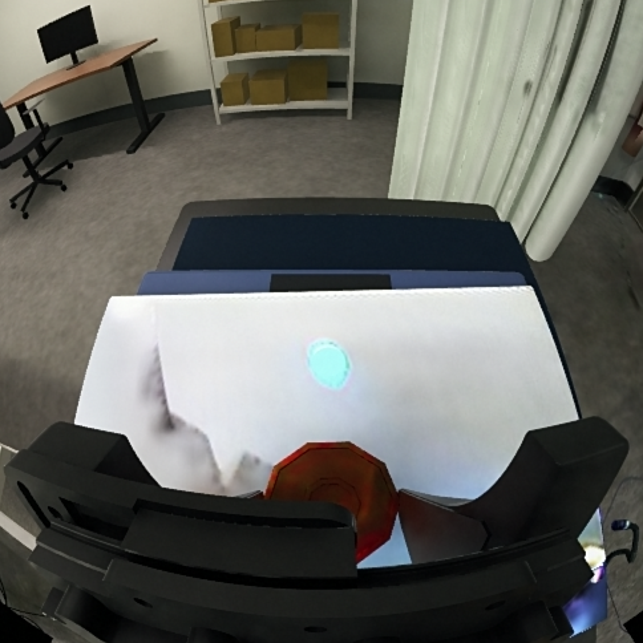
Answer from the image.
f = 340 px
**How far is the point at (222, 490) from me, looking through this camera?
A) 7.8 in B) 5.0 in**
A

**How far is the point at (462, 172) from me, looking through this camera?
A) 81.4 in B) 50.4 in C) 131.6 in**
B

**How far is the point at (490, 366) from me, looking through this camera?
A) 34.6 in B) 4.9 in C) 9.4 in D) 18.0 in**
C

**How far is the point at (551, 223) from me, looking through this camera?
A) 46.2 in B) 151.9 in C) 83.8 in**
A

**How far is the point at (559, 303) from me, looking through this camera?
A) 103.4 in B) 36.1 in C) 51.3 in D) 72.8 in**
C

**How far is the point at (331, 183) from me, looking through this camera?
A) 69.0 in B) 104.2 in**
A

